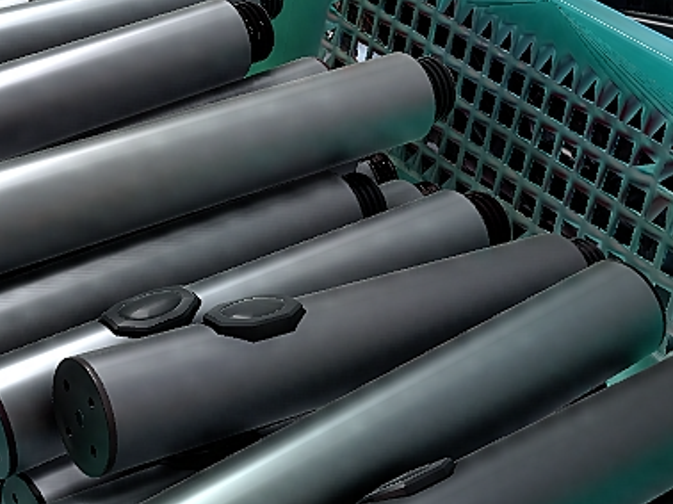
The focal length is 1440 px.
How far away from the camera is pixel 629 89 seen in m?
0.46

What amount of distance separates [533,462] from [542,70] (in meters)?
0.24

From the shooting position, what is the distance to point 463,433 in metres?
0.31

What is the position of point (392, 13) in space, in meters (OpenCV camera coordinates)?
(0.022, -0.094, 0.567)

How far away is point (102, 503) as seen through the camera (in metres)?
0.29

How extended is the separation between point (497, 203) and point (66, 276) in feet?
0.39

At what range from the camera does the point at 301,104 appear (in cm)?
37.8

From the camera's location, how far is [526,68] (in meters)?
0.50

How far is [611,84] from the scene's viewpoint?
470 mm

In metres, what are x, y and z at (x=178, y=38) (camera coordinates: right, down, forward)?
(-0.046, -0.062, 0.416)

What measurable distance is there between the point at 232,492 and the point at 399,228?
0.353 feet

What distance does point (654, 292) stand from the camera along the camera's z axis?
0.35 metres

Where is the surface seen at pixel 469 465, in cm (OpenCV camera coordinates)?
(2.6, 4.2, 29.0)

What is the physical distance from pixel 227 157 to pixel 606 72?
0.529 feet

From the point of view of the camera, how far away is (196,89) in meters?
0.43

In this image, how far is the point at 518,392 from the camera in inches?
12.55
